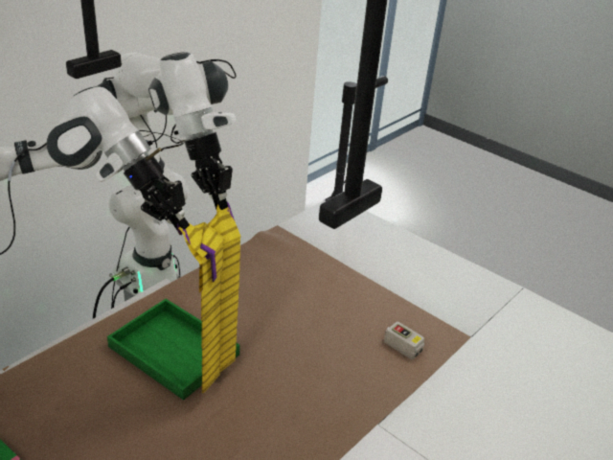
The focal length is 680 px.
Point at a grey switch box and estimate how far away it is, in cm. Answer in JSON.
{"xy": [405, 344], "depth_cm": 191.6}
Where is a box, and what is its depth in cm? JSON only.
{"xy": [162, 327], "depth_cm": 195.5}
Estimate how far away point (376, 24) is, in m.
0.733
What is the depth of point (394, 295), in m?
2.154
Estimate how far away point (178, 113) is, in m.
1.488
